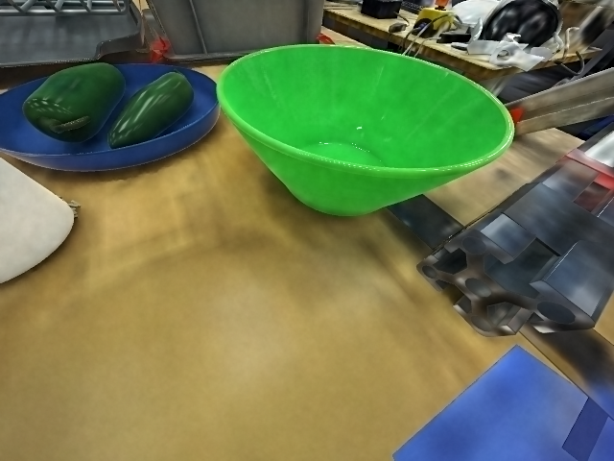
1. So how far away from us is the bright green bowl at (396, 124) in this picture? No need to be exact.
0.16 m.
2. distance camera the green vegetable at (74, 105)
No need to be exact.
0.14 m.
3. Let me know the depth of the surface at (137, 36). No need to be exact.
0.25 m.
4. What is the distance between the camera and the surface at (60, 96)? No need to be exact.
0.14 m.
5. Say the depth of the surface at (317, 61). No need to be exact.
0.15 m.
6. What's the distance to the surface at (409, 190) from the camera position? No need to be exact.
0.08 m.
7. Please tell me the depth of the surface at (18, 268) as seen from the camera. No need to be exact.
0.10 m.
8. Is the surface at (109, 119) in excess of 0.4 m from the lens?
No.
